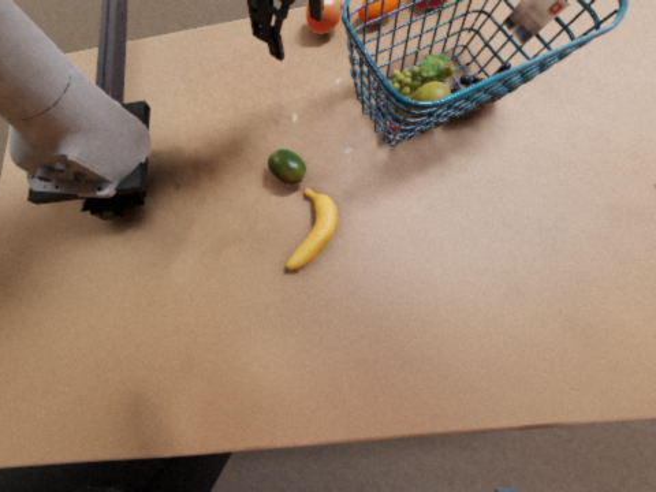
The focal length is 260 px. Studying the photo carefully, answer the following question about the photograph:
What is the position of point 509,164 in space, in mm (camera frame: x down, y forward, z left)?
(-152, 558, -321)

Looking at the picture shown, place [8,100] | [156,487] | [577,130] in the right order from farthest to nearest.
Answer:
1. [577,130]
2. [156,487]
3. [8,100]

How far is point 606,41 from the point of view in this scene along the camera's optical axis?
2.088ft

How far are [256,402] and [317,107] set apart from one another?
1.906ft

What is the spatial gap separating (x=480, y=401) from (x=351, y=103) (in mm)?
583

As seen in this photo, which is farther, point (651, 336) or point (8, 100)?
point (651, 336)

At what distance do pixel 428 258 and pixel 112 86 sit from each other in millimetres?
746

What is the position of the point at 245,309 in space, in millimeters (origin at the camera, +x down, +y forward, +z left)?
(114, 457, 157)

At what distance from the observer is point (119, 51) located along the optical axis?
550 mm

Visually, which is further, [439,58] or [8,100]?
[439,58]

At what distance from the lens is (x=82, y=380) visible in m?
0.40

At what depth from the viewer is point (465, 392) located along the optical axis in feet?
1.50

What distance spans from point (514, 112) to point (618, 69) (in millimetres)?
218

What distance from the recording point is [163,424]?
40.2cm

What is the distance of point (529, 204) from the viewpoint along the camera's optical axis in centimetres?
54.2

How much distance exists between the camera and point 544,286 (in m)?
0.51

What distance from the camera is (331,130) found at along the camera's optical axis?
553 mm
